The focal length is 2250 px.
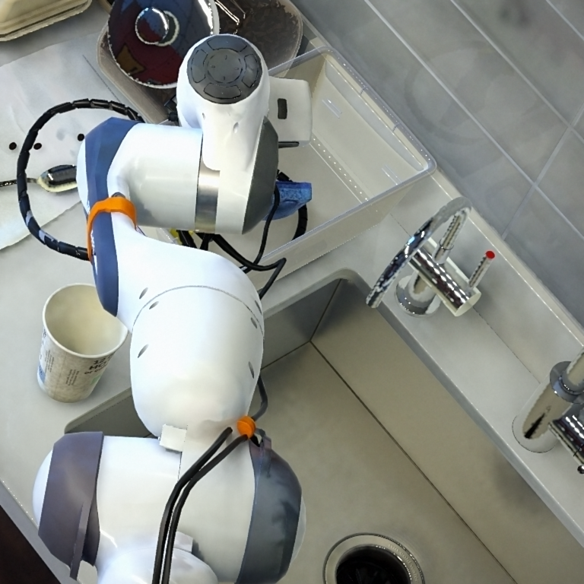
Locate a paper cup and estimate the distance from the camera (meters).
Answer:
(64,368), 2.262 meters

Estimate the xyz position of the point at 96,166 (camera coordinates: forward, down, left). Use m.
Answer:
(2.032, -0.114, 0.177)

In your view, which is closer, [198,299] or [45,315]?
[198,299]

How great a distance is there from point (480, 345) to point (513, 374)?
0.049m

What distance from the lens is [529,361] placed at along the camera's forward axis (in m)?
2.499

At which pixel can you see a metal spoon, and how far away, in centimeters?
[56, 175], 247.7 centimeters

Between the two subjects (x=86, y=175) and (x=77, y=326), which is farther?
(x=77, y=326)

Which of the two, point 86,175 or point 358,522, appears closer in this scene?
point 86,175

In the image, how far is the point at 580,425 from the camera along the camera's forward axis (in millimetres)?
2381

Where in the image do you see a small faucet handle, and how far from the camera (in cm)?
[487,263], 239.2 cm

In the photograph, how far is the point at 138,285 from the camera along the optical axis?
74.29 inches

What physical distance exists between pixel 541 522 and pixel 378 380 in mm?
261

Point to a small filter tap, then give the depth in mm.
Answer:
(426,280), 2458 mm

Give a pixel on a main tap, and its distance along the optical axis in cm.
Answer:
(561,403), 236.6 cm

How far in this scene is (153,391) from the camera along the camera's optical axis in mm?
1783

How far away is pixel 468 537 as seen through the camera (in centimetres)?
256.2

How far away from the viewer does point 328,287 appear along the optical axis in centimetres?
254.5

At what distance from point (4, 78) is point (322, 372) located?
50.1 cm

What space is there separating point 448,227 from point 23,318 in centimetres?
46.2

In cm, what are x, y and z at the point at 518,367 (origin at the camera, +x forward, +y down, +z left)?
(250.6, 8.4, -25.3)

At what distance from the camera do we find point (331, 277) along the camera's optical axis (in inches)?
99.08

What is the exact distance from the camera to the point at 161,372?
1780 mm
